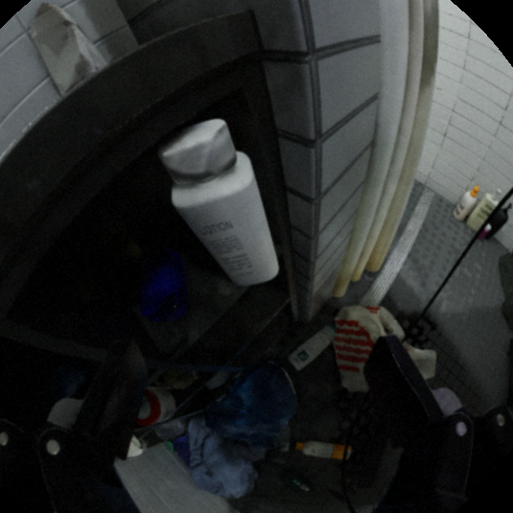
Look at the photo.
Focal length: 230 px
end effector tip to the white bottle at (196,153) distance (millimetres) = 116
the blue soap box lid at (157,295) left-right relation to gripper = left
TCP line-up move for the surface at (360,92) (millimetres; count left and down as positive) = -111, -140
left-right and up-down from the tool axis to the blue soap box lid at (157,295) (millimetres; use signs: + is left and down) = 124, 118
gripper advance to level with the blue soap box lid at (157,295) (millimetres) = 191
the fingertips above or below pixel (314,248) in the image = below
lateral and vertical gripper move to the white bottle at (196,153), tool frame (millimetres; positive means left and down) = 35, -66
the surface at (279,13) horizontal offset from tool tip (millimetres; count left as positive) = -17
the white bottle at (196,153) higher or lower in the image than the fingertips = higher
